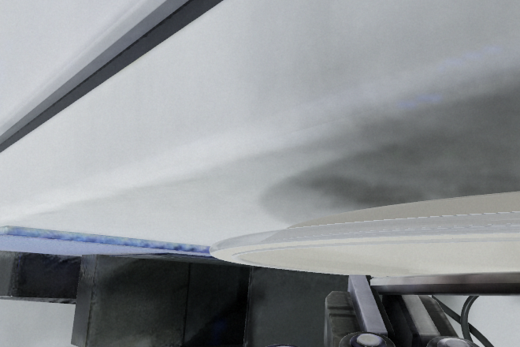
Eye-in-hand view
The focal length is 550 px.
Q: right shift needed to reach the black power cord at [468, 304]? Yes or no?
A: yes
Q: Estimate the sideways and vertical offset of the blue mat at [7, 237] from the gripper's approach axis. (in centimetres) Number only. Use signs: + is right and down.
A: [-18.7, 3.1]
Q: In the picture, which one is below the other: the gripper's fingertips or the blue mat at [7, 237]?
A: the gripper's fingertips
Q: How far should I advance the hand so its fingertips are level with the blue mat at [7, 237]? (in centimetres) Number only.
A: 15.2
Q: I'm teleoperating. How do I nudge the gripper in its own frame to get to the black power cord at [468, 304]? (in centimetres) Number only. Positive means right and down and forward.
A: [16.4, 18.3, 37.2]
